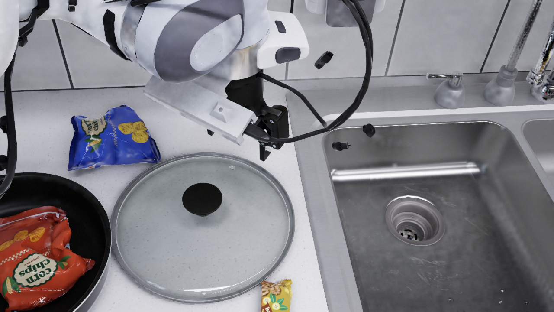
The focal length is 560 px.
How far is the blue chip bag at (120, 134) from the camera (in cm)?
89.5
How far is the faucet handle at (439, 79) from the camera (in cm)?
103.8
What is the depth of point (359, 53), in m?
1.072
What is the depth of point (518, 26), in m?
1.071
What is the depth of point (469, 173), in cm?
112.1
